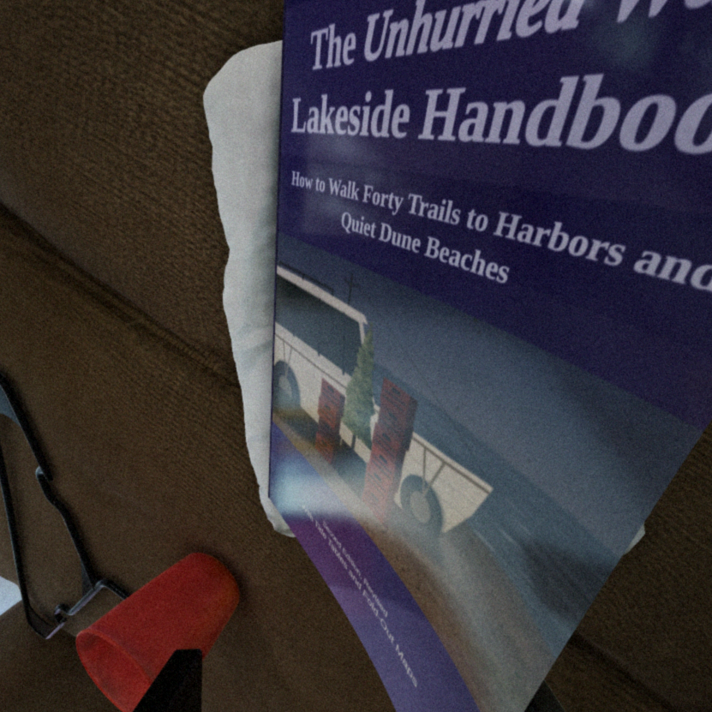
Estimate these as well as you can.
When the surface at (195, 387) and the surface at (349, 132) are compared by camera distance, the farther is the surface at (195, 387).
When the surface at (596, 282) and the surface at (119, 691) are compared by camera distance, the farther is the surface at (119, 691).
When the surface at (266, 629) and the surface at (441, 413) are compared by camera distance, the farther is the surface at (266, 629).
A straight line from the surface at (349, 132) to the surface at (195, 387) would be 196 millimeters long.
